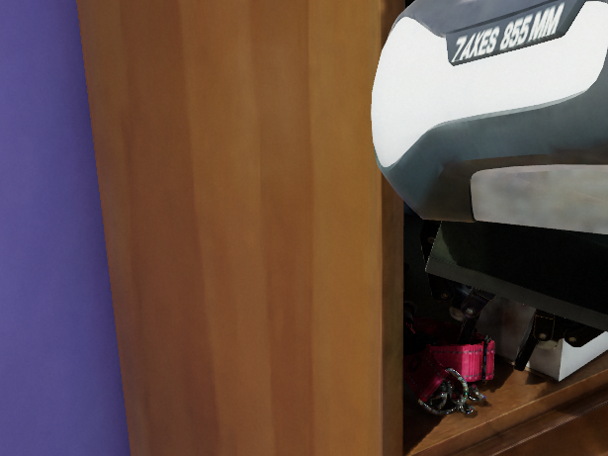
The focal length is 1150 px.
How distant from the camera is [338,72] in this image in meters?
0.618

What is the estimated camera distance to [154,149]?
0.845 metres

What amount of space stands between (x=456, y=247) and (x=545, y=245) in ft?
0.146

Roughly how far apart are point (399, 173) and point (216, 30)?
0.296m

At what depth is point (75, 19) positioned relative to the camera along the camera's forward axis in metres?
0.912

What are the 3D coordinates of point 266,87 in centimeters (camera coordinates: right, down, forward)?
(-2.2, -8.3, 68.7)

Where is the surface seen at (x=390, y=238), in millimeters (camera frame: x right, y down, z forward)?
(47, 6, 625)

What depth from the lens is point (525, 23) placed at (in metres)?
0.352

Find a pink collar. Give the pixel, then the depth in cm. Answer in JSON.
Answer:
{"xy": [445, 362], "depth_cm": 73.9}

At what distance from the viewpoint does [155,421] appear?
0.984 metres

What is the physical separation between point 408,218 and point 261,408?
0.295 m

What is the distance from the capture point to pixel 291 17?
0.645 meters

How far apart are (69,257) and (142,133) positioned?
0.170 metres

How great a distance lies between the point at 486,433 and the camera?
72.6 cm

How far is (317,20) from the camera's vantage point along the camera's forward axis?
24.54 inches
